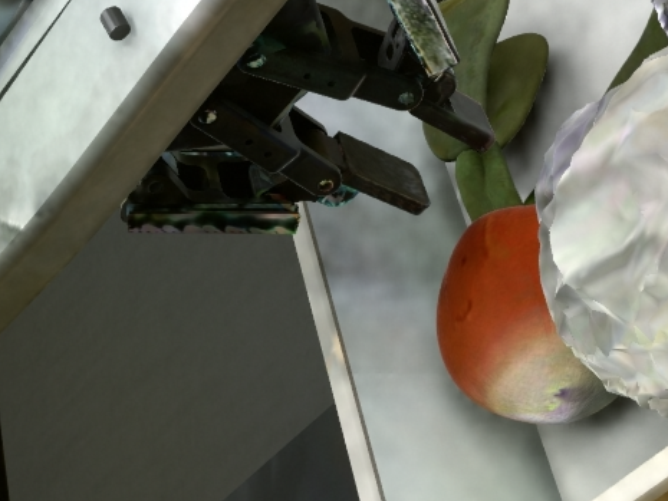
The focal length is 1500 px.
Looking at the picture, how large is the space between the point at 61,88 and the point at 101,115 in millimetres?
17

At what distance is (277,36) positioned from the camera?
0.456 metres

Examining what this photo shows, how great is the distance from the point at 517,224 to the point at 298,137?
80 millimetres

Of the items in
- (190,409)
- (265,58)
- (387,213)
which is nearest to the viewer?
(265,58)

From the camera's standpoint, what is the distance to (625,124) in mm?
399

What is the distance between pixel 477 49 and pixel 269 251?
162.3cm

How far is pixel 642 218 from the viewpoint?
393mm

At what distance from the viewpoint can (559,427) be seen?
0.549 meters

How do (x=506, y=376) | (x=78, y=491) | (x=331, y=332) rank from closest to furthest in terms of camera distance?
(x=506, y=376)
(x=331, y=332)
(x=78, y=491)

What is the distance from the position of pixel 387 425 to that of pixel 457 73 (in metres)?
0.143

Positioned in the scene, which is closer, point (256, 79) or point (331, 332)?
point (256, 79)

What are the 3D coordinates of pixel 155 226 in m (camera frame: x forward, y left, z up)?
(0.495, 0.059, 0.008)

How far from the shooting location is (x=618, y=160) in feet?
1.303

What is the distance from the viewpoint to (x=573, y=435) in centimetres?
54.2

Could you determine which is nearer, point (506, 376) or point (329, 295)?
point (506, 376)

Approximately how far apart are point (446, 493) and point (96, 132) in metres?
0.220

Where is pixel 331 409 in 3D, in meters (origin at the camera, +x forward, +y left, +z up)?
(0.787, 0.002, -0.083)

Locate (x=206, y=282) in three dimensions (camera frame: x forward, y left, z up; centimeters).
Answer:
(229.2, 19.5, -4.8)

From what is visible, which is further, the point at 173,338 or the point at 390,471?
the point at 173,338

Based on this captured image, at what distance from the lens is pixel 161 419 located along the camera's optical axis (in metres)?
2.266

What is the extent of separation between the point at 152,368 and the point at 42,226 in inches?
78.14

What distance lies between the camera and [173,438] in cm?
222.7

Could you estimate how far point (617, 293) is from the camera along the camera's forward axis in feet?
1.300
